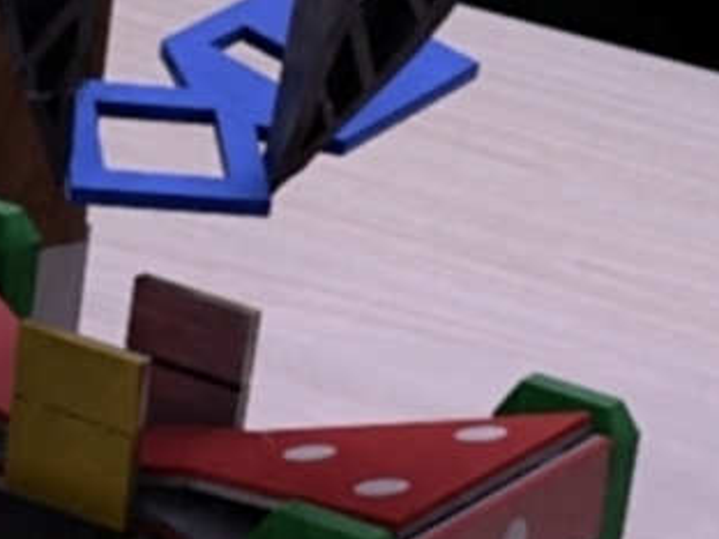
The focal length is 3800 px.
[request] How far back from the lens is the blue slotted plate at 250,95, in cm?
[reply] 54.4 cm
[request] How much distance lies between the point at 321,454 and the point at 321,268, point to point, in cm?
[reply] 25.6 cm
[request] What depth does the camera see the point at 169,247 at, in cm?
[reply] 76.7 cm
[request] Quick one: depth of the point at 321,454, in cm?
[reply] 51.3 cm
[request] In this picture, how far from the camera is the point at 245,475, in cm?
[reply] 50.6 cm
